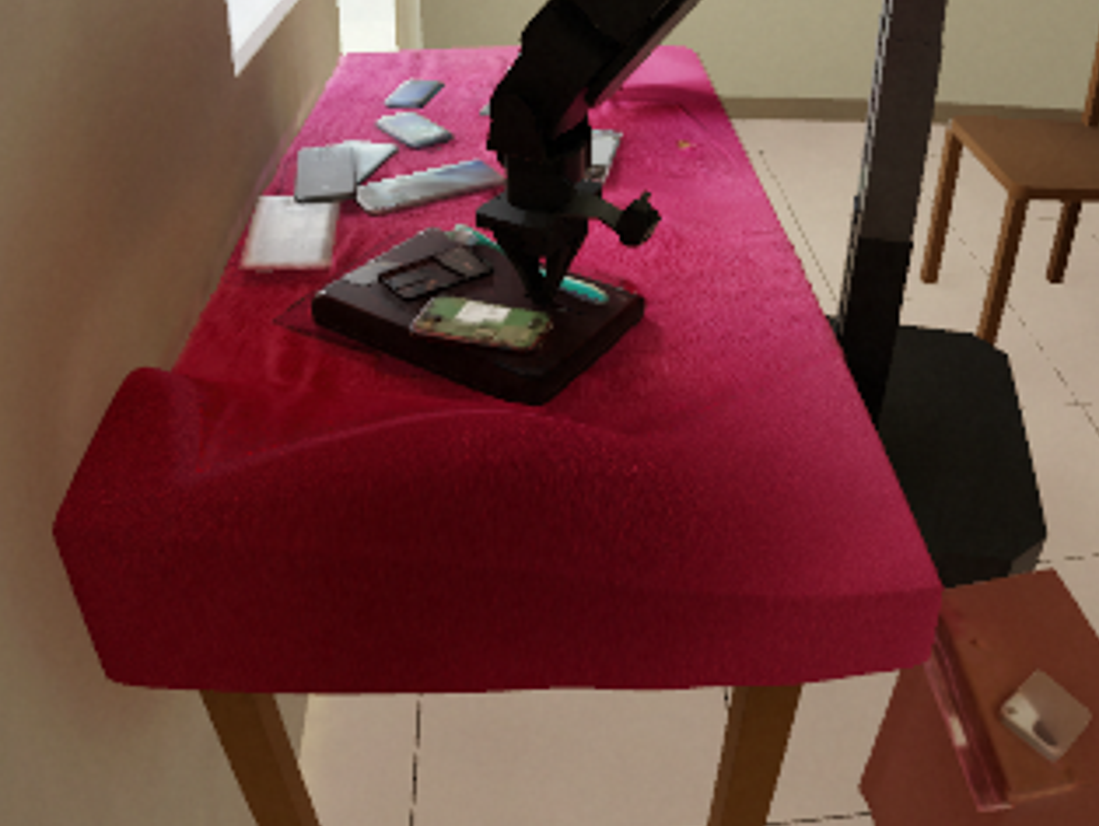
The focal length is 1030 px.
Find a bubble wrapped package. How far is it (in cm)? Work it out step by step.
Position in the image: (281, 222)
Endpoints: (249, 232), (335, 232)
Size in pixels = 335 - 249 = 86 px
Actual size ≈ 9.2 cm
Distance from the camera = focal length × actual size / size in pixels = 1030 × 9.2 / 86 = 110.2 cm
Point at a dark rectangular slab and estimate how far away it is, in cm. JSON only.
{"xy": [484, 372], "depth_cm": 81.8}
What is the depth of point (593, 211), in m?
0.81
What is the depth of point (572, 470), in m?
0.65
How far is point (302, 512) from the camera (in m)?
0.61
